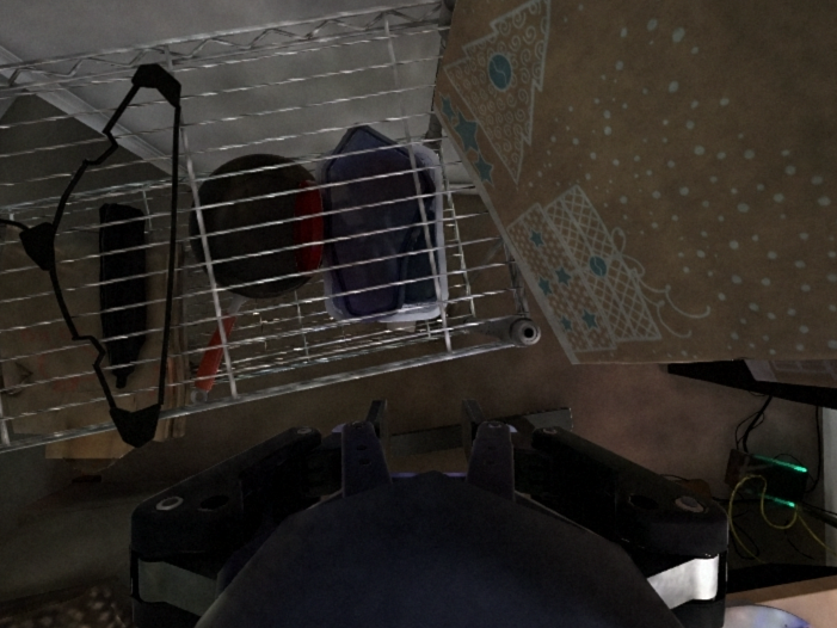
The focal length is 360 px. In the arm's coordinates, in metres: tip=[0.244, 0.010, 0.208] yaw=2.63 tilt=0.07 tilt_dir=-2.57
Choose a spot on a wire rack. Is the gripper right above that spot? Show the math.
Wire rack: at (510, 332)
Where the gripper would land: (416, 362)
Offset right in the picture ≈ 0.103 m
Offset up in the picture ≈ 0.033 m
Picture right, in the arm's axes = (cos(yaw), sin(yaw)) = (cos(2.63), sin(2.63)) = (-0.872, 0.490)
Picture up, in the arm's axes = (-sin(yaw), cos(yaw)) = (-0.490, -0.872)
Move = offset right · picture right + offset up · picture up = 0.103 · (-0.872, 0.490) + 0.033 · (-0.490, -0.872) = (-0.106, 0.022) m
New position = tip + move = (0.244, 0.010) + (-0.106, 0.022) = (0.138, 0.032) m
Distance to move = √((-0.106)² + 0.022²) = 0.108 m
Lined up (within 0.02 m)? 0.108 ≥ 0.02, so no
